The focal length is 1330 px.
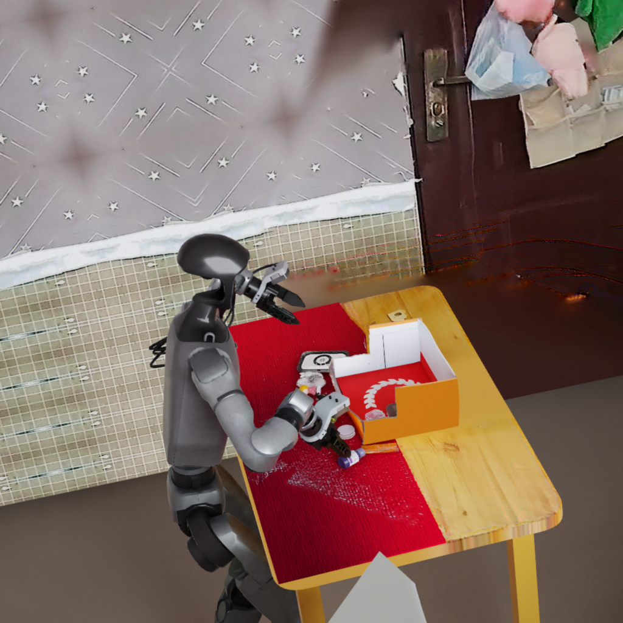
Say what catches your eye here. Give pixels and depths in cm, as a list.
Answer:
- orange cardboard box (421,389): 278.8 cm

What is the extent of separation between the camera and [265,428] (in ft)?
8.098

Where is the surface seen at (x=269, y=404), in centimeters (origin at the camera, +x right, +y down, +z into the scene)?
(-9.6, 21.1, 302.0)

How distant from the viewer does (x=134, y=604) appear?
361.4 centimetres

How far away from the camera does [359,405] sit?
294.9 cm

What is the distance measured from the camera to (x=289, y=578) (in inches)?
97.60

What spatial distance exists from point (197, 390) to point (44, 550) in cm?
148.3

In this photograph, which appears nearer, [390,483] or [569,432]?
[390,483]

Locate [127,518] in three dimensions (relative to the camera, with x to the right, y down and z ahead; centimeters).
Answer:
(-55.0, 61.9, 396.2)

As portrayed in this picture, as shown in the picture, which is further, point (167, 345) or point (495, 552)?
point (495, 552)

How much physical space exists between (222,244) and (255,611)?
99.4 cm

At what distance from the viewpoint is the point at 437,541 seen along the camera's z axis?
2.513 metres

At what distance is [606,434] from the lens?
400.7cm

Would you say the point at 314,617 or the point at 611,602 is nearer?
the point at 314,617

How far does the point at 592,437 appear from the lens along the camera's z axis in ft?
13.135

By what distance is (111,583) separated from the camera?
3705 millimetres

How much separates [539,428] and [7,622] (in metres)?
1.672

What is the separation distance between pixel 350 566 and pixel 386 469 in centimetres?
30.3
